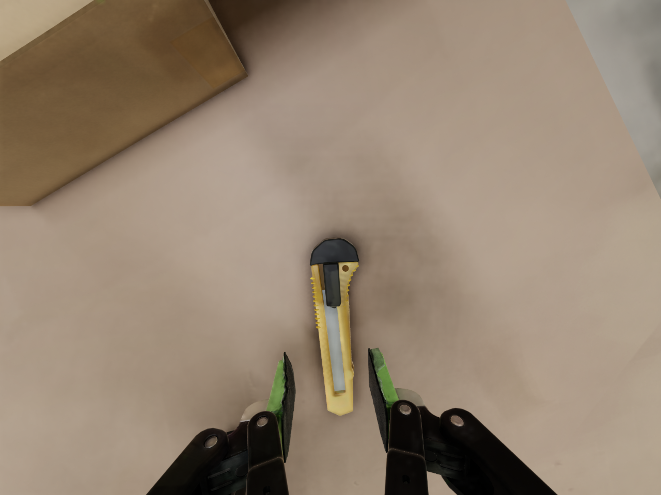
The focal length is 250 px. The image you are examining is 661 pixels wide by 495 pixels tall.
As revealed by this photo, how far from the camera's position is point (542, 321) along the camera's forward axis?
0.684 ft

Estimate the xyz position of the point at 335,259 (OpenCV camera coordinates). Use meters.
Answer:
(0.004, 0.008, 0.184)

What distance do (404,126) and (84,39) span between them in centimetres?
16.9

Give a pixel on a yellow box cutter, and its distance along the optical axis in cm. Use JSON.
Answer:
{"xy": [334, 312], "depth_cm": 19.3}

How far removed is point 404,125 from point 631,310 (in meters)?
0.243

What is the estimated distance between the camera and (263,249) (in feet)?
0.631

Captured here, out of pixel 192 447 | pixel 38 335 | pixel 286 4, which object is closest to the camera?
pixel 192 447

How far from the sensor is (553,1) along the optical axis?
0.167 meters

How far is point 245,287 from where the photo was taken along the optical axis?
19.7 centimetres

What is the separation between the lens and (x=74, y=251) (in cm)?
18.9

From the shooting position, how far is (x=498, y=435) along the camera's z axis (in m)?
0.227

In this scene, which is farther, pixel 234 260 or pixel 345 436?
pixel 345 436

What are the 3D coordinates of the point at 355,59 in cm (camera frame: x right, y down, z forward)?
(1.7, -12.8, 17.1)

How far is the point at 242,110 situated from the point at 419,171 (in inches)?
5.23

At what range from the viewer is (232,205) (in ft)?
0.610

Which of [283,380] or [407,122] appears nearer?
[283,380]

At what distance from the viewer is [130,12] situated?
9.7 cm

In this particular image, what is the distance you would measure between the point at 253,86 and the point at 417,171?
13.0 cm
